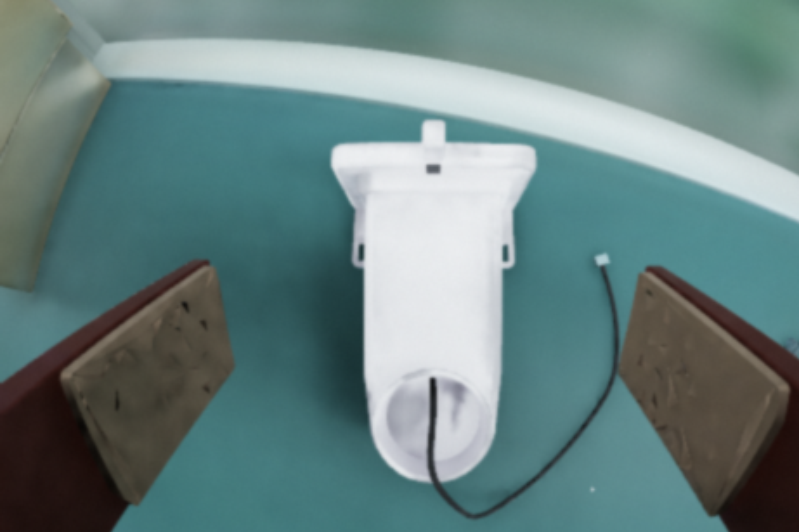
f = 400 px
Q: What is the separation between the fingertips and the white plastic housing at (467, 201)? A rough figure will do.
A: Roughly 0.11 meters.
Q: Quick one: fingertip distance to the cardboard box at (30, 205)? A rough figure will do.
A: Roughly 0.34 meters.
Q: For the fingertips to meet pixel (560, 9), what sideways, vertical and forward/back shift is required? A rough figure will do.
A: 0.10 meters to the right, 0.14 meters up, 0.25 meters forward.
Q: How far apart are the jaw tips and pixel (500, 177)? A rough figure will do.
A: Roughly 0.11 meters.
